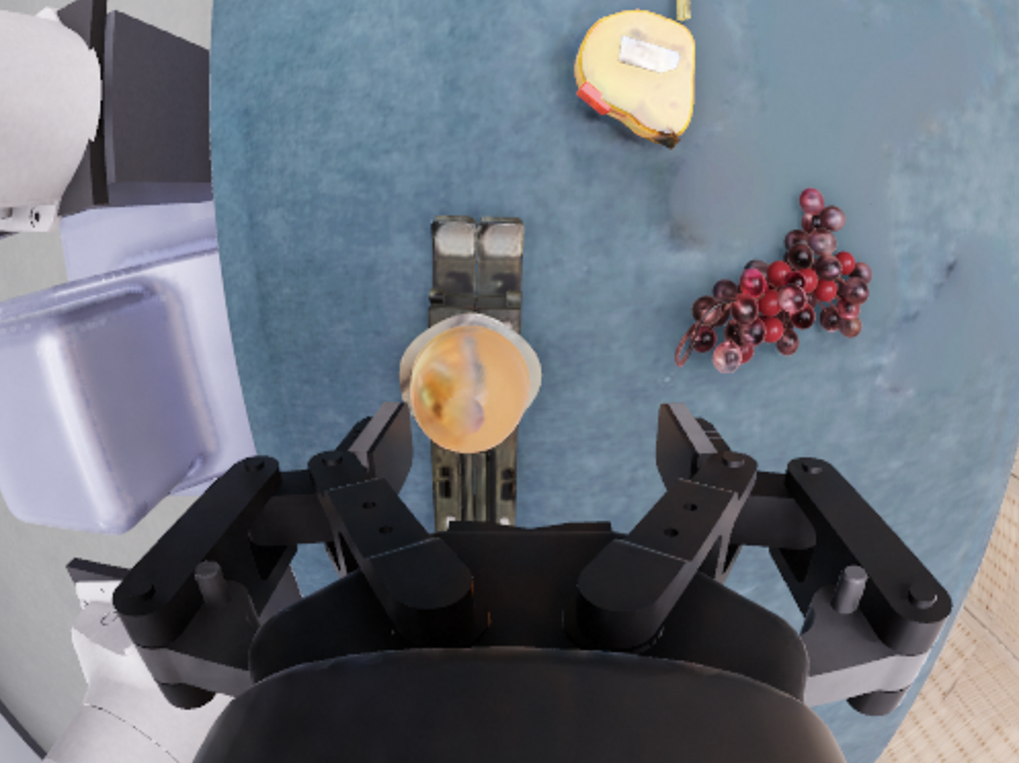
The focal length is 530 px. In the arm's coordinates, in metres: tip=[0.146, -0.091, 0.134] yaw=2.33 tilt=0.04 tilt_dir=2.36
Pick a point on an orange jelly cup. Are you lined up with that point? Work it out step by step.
Orange jelly cup: at (484, 357)
Going straight down, the gripper lands at: (525, 314)
Offset right in the image: about -0.022 m
Offset up in the image: about -0.011 m
Image right, in the arm's axes = (cos(yaw), sin(yaw)) = (cos(2.33), sin(2.33)) = (-0.688, 0.725)
Image up, in the arm's axes = (-sin(yaw), cos(yaw)) = (-0.725, -0.688)
Move = offset right * image right + offset up * image up = -0.022 * (-0.688, 0.725) + (-0.011) * (-0.725, -0.688) = (0.023, -0.008) m
New position = tip + move = (0.146, -0.091) + (0.023, -0.008) = (0.169, -0.099) m
Distance to move = sqrt(0.023^2 + (-0.008)^2) = 0.024 m
Lined up (within 0.02 m)? 0.024 >= 0.02, so no
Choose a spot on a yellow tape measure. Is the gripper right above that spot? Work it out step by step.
Yellow tape measure: at (642, 54)
Going straight down, the gripper lands at: (525, 314)
Offset right in the image: about 0.067 m
Offset up in the image: about 0.156 m
Image right, in the arm's axes = (cos(yaw), sin(yaw)) = (cos(2.33), sin(2.33)) = (-0.688, 0.725)
Image up, in the arm's axes = (-sin(yaw), cos(yaw)) = (-0.725, -0.688)
Move = offset right * image right + offset up * image up = 0.067 * (-0.688, 0.725) + 0.156 * (-0.725, -0.688) = (-0.159, -0.059) m
New position = tip + move = (0.146, -0.091) + (-0.159, -0.059) = (-0.013, -0.150) m
Distance to move = sqrt((-0.159)^2 + (-0.059)^2) = 0.170 m
Lined up (within 0.02 m)? 0.170 >= 0.02, so no
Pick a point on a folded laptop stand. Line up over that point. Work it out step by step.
Folded laptop stand: at (460, 253)
Going straight down, the gripper lands at: (525, 314)
Offset right in the image: about -0.039 m
Offset up in the image: about 0.039 m
Image right, in the arm's axes = (cos(yaw), sin(yaw)) = (cos(2.33), sin(2.33)) = (-0.688, 0.725)
Image up, in the arm's axes = (-sin(yaw), cos(yaw)) = (-0.725, -0.688)
Move = offset right * image right + offset up * image up = -0.039 * (-0.688, 0.725) + 0.039 * (-0.725, -0.688) = (-0.001, -0.055) m
New position = tip + move = (0.146, -0.091) + (-0.001, -0.055) = (0.145, -0.146) m
Distance to move = sqrt((-0.001)^2 + (-0.055)^2) = 0.055 m
Lined up to begin with (within 0.02 m)? 0.055 >= 0.02, so no
